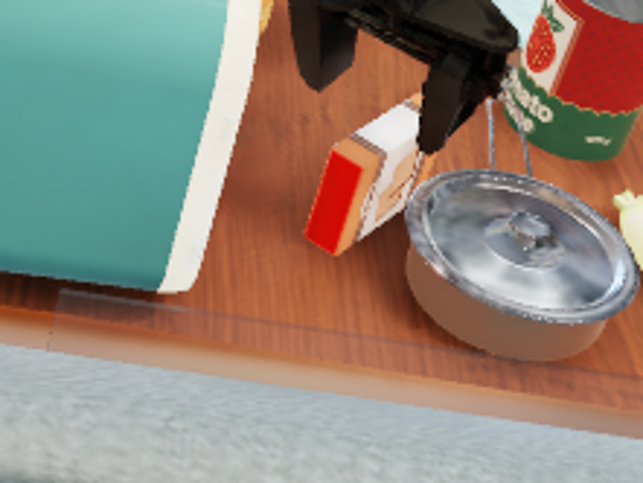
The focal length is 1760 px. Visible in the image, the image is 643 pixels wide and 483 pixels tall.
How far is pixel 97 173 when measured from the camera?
0.621 meters

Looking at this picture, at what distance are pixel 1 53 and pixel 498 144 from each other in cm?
32.6

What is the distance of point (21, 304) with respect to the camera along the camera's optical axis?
668 mm

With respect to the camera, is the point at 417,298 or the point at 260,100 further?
the point at 260,100

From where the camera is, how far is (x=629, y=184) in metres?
0.849

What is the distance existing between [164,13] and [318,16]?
104mm

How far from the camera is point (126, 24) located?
0.590m

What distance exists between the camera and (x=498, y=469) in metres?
0.492

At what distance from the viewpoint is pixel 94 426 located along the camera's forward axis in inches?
18.20

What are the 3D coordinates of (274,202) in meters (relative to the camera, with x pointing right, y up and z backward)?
(-0.020, 0.017, -0.763)

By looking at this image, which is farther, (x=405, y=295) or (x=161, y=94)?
(x=405, y=295)

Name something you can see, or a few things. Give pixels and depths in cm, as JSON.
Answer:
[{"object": "silver cookware", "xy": [560, 269], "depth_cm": 72.4}, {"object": "tomato sauce can", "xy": [565, 94], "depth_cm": 83.4}]

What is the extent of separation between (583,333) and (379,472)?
0.847 feet

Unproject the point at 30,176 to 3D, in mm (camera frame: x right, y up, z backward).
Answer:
(-103, 23, -619)

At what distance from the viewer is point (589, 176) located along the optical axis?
33.32 inches

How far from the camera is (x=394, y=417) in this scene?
543 mm

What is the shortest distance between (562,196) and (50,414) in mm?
359

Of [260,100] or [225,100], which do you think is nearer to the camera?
[225,100]
